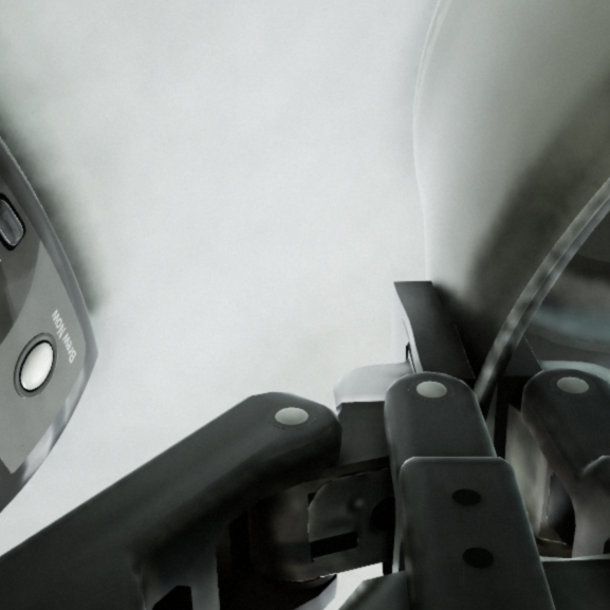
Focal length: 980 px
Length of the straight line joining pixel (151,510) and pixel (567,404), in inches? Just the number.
2.1
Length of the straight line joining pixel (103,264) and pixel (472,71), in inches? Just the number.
4.5
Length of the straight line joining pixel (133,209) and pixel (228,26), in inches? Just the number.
2.0
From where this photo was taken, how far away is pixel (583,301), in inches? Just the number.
10.4
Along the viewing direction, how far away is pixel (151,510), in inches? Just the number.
4.0
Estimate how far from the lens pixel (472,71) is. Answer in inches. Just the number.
6.3
